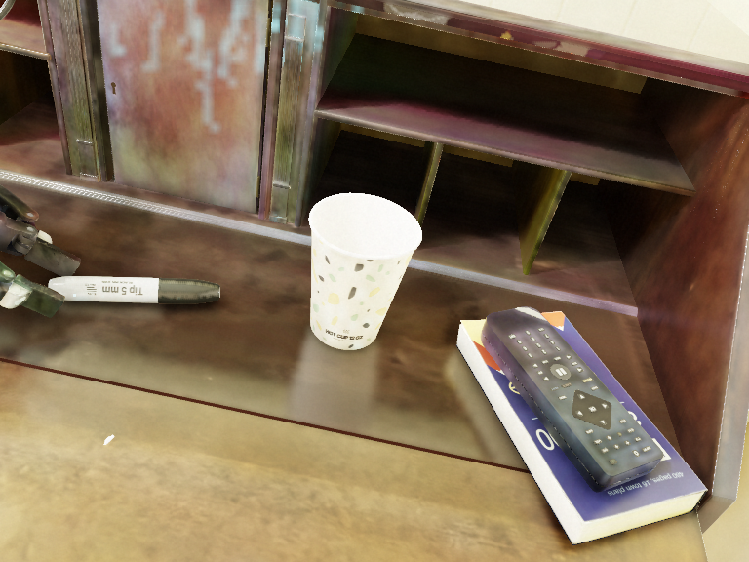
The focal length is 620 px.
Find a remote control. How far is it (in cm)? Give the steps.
Pixel: (517, 332)
Opposite edges: (490, 313), (635, 478)
Span in pixels = sqrt((635 - 490)**2 + (478 - 313)**2) = 220 px
Actual span ~ 16.1 cm
Distance = focal length * actual span / span in pixels = 620 * 16.1 / 220 = 45.4 cm
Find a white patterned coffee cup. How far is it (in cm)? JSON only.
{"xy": [341, 263], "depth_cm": 45.8}
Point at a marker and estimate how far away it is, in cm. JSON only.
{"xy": [120, 289], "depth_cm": 51.3}
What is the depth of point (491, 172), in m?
0.816
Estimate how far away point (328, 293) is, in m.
0.485
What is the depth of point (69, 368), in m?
0.461
